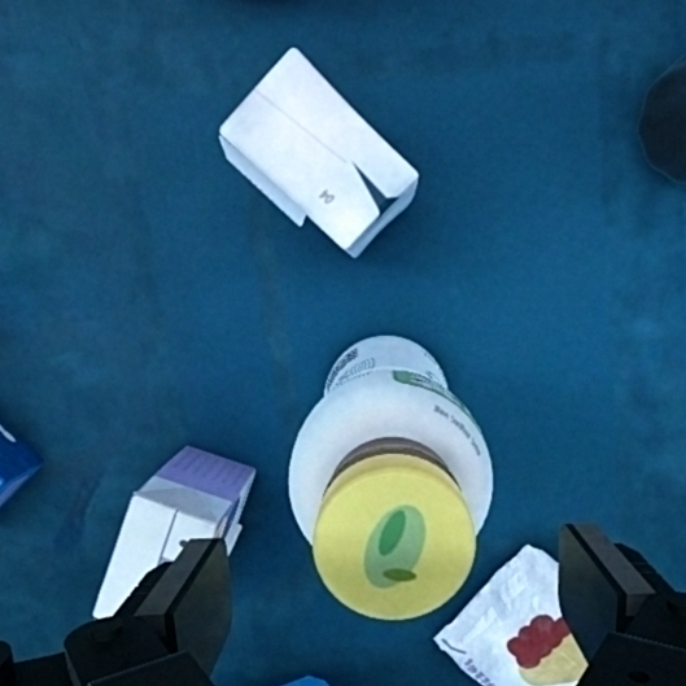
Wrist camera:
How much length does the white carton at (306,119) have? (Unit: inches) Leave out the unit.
3

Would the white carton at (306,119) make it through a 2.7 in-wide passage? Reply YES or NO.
YES

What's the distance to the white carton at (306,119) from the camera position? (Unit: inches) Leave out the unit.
10

